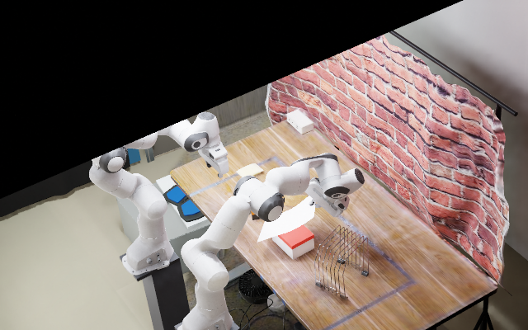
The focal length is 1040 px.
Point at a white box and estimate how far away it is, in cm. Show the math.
Position in the image: (301, 124)
Opposite edges: (290, 112), (310, 131)
Size in pixels = √((310 - 290)² + (131 - 112)²) = 28 px
Real size ≈ 14.3 cm
Depth = focal length × real size / size in pixels = 1040 × 14.3 / 28 = 531.1 cm
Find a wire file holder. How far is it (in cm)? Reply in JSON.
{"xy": [363, 273], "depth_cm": 429.9}
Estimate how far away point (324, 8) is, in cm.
290.9
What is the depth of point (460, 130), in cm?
400.1
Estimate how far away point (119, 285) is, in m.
5.617
